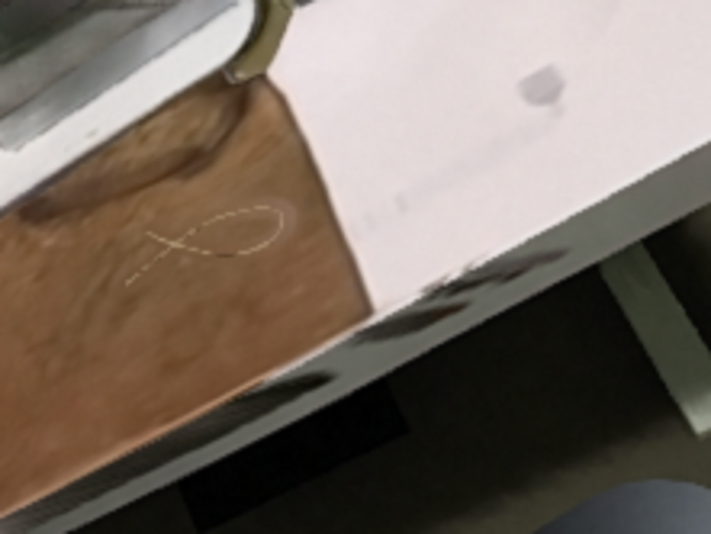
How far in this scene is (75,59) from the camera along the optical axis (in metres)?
0.314

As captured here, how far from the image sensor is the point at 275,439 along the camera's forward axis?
3.205ft

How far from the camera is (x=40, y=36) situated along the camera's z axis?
0.301 metres

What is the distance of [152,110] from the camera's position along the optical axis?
29.7 cm

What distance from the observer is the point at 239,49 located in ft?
0.953

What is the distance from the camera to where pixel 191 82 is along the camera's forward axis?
294mm

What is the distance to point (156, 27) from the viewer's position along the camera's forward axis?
12.14 inches

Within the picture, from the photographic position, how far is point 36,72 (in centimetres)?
31.3
